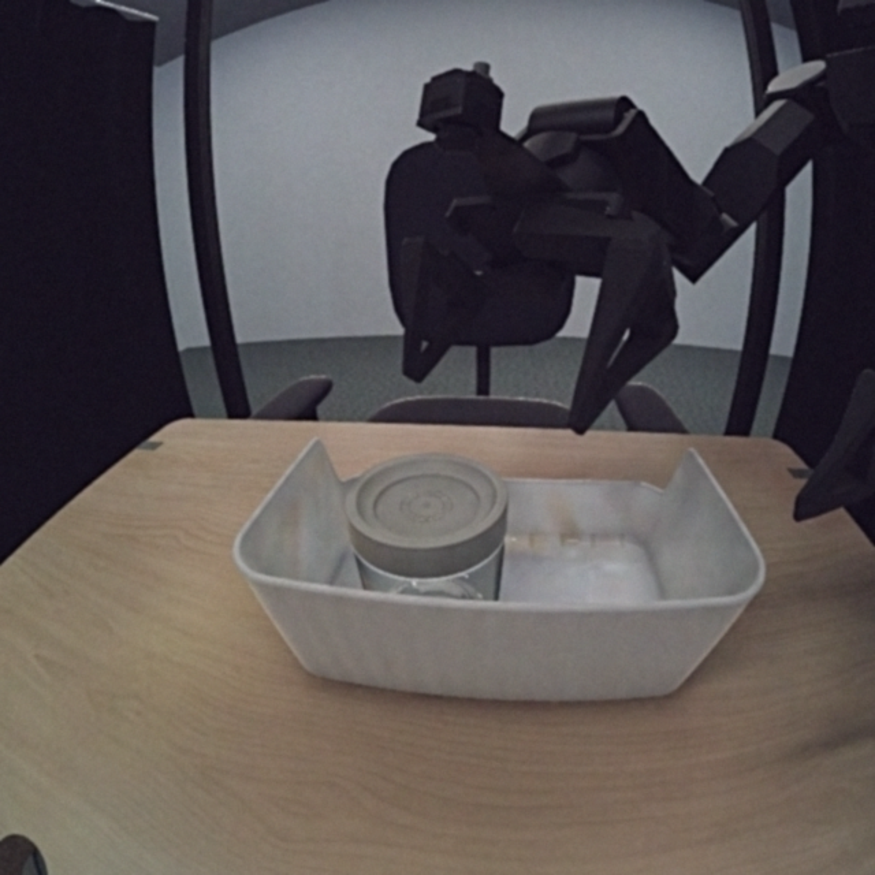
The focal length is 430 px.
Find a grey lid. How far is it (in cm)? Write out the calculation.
Position in the image: (455, 503)
Opposite edges: (346, 516), (507, 516)
Size in the image = 507 - 346 = 161 px
Real size ≈ 7.3 cm
Distance from the camera = focal length × real size / size in the image = 430 × 7.3 / 161 = 19.5 cm
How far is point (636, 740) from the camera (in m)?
0.156
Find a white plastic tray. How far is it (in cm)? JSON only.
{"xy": [566, 585], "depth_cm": 25.2}
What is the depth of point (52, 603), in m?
0.225
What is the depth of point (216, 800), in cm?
13.1
